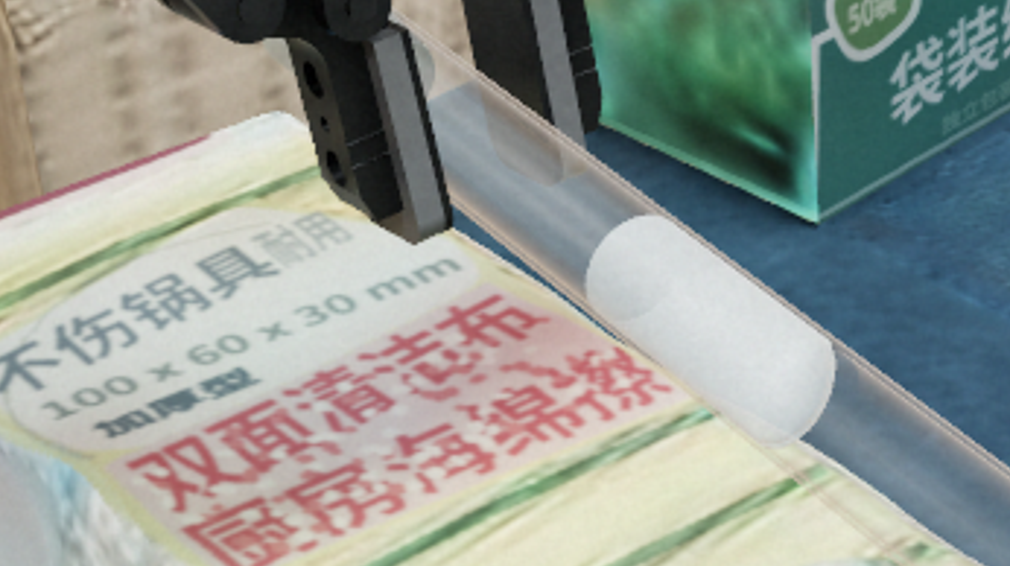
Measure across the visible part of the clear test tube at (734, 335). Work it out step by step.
Physical span ≈ 2.0 cm
Edge pixels: (689, 396), (770, 289)
Apparent span = sqrt((770 - 689)^2 + (396 - 289)^2) = 134 px
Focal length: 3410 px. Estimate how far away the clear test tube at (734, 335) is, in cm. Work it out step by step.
Distance = focal length * physical span / apparent span = 3410 * 2.0 / 134 = 50.9 cm
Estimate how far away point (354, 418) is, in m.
0.621
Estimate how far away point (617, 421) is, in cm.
61.6
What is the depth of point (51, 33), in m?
1.233
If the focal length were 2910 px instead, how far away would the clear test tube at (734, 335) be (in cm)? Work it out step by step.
Distance = focal length * physical span / apparent span = 2910 * 2.0 / 134 = 43.4 cm
